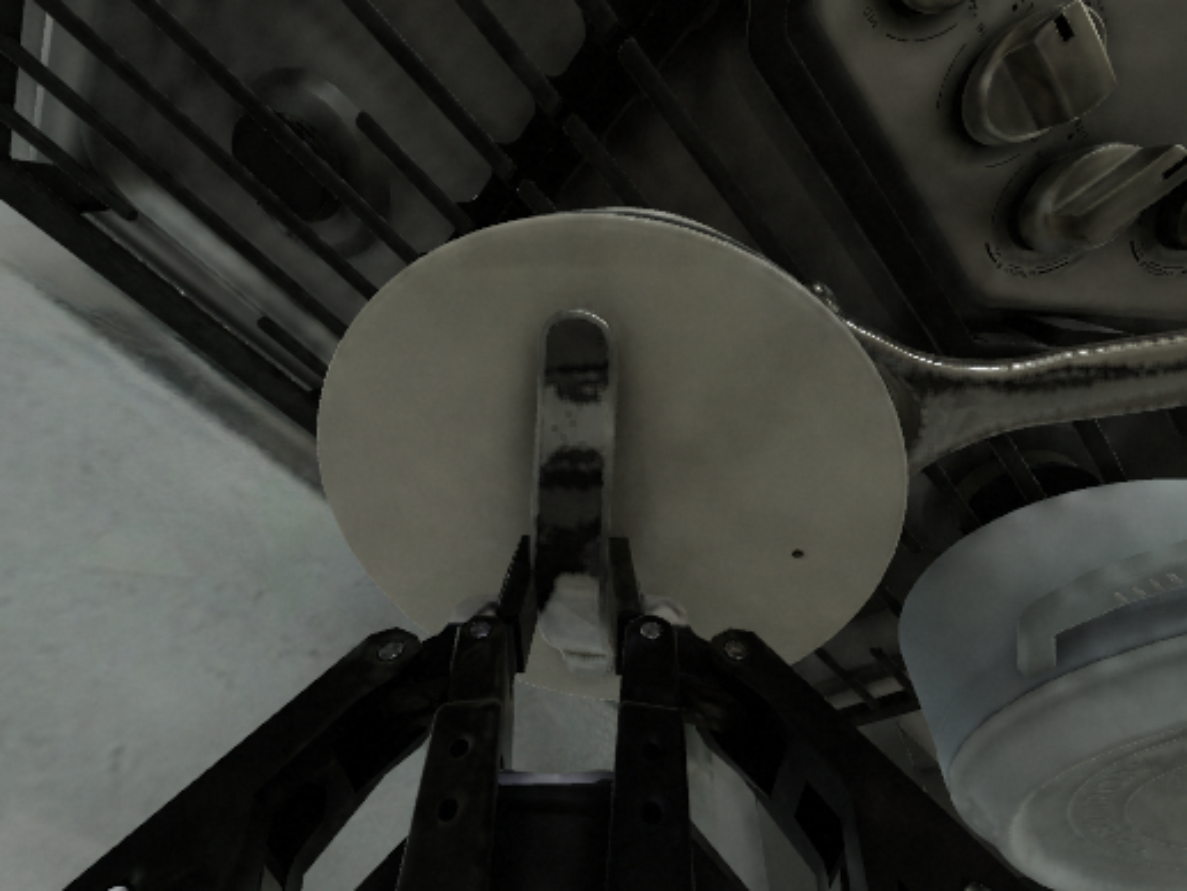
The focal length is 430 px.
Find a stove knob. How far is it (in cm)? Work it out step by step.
Location: (1107, 203)
Endpoints: (1072, 151), (1129, 227)
Size in pixels = sqrt((1129 - 1072)^2 + (227 - 151)^2) = 95 px
Actual size ≈ 4.3 cm
Distance = focal length * actual size / size in pixels = 430 * 4.3 / 95 = 19.5 cm
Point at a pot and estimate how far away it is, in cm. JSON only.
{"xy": [1112, 543], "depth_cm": 21.1}
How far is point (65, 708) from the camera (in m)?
0.200
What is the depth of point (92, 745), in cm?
20.0
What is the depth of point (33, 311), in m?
0.278
